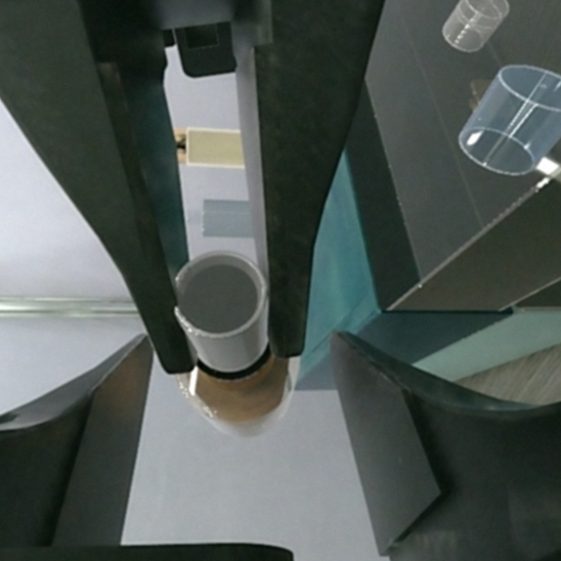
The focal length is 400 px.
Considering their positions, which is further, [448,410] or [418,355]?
[418,355]

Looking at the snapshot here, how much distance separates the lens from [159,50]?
12.2 centimetres

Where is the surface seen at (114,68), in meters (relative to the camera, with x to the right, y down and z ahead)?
(-0.025, -0.032, 0.056)

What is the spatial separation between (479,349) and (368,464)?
0.728 feet

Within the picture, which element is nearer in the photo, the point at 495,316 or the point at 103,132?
the point at 103,132

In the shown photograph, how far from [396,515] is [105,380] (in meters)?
0.075

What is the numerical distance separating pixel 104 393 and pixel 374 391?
67mm

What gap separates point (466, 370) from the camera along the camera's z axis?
37.2 centimetres

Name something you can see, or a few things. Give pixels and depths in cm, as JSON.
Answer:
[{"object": "translucent bottle", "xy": [217, 225], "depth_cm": 40.2}]

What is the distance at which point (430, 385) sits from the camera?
0.092 m

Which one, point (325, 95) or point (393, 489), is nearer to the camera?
point (325, 95)

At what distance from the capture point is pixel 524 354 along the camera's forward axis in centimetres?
33.0

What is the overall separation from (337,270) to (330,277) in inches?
0.63

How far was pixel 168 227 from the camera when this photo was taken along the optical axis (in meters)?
0.078

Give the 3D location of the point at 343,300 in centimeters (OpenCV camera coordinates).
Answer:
(4.1, 1.2, 27.6)

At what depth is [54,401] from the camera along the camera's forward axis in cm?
8.3

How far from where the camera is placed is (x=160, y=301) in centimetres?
7.3

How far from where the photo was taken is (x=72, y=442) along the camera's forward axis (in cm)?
7.9
